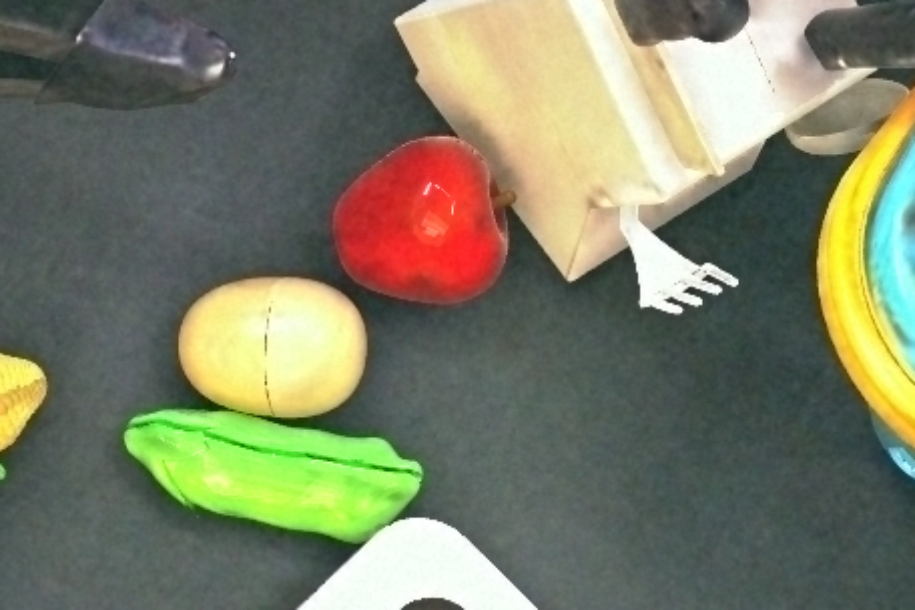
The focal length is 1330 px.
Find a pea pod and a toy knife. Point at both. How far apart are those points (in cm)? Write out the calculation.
Pea pod: at (241, 486), depth: about 39.4 cm
Toy knife: at (709, 7), depth: about 25.9 cm
Gap across the image: about 15.4 cm
Depth gap = 39.4 - 25.9 = 13.5 cm
Distance = sqrt(gap across the image^2 + depth gap^2) = sqrt(15.4^2 + 13.5^2) = 20.5 cm
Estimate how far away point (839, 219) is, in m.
0.311
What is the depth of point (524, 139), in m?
0.402
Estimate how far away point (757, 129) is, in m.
0.343
